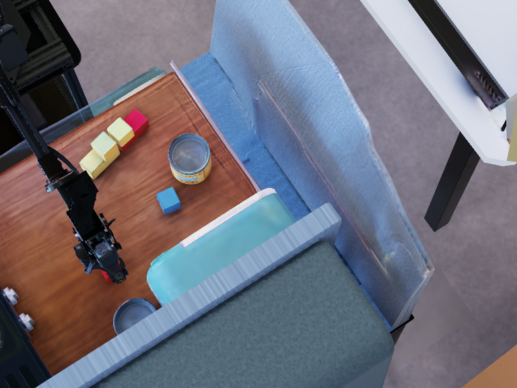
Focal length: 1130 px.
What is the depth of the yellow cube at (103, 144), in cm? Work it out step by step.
Real span ≈ 3.8 cm
Edge pixels: (96, 137), (113, 154)
Span in the image = √((113 - 96)² + (154 - 137)²) = 24 px
Depth = focal length × real span / span in the image = 1130 × 3.8 / 24 = 178.9 cm
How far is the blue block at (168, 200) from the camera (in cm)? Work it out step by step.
Real span ≈ 3.7 cm
Edge pixels: (164, 190), (173, 211)
Span in the image = √((173 - 164)² + (211 - 190)²) = 23 px
Depth = focal length × real span / span in the image = 1130 × 3.7 / 23 = 181.8 cm
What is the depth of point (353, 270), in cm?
200.2
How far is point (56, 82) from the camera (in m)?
2.428
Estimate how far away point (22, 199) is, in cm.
178.7
